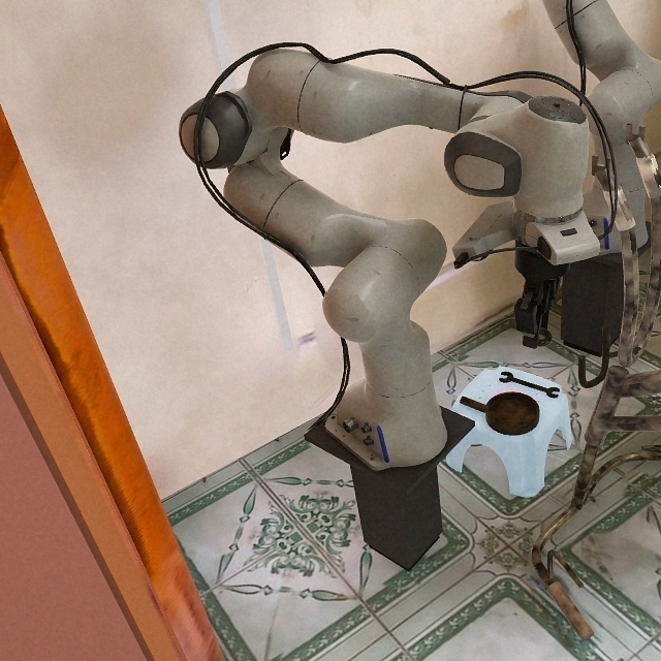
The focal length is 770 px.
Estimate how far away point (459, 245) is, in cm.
103.3
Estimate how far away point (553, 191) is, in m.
0.954
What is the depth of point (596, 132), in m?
1.552
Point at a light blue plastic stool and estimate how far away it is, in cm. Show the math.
Location: (531, 455)
Opposite edges: (453, 404), (548, 444)
Apparent size = √((548 − 453)² + (444 − 404)²) = 103 px
True size ≈ 21.1 cm
Depth = focal length × true size ÷ apparent size = 770 × 21.1 ÷ 103 = 157.7 cm
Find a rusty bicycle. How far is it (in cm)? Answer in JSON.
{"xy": [605, 413], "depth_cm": 133.2}
